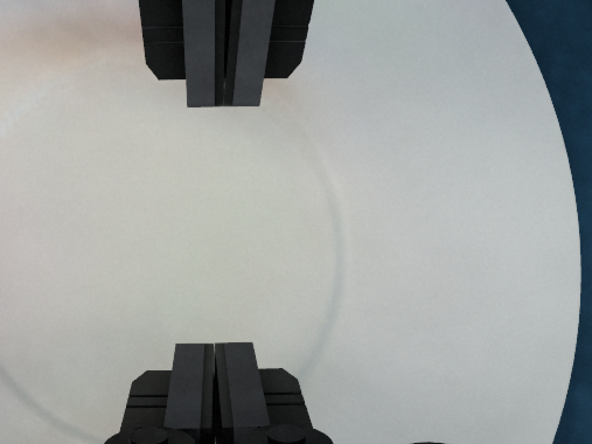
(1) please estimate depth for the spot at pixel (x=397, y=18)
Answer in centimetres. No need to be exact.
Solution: approximately 22 cm
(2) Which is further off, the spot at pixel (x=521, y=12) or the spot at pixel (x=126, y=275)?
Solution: the spot at pixel (x=521, y=12)
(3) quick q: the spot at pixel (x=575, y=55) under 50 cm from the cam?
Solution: yes
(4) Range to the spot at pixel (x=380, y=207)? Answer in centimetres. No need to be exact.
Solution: approximately 22 cm
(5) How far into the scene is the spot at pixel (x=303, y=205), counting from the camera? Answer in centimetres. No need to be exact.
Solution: approximately 21 cm
